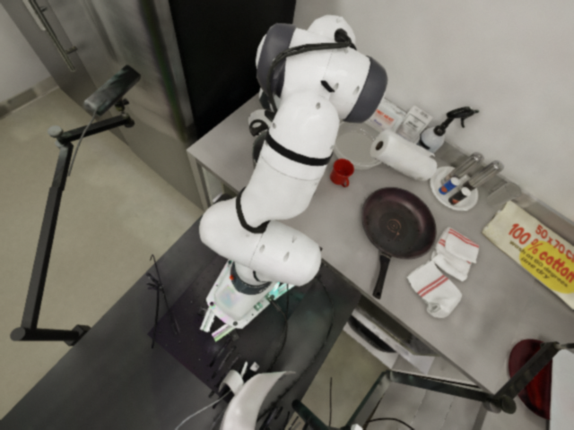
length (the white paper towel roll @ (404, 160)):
0.30 metres
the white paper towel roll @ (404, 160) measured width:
0.14 metres
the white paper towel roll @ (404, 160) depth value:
1.20 metres
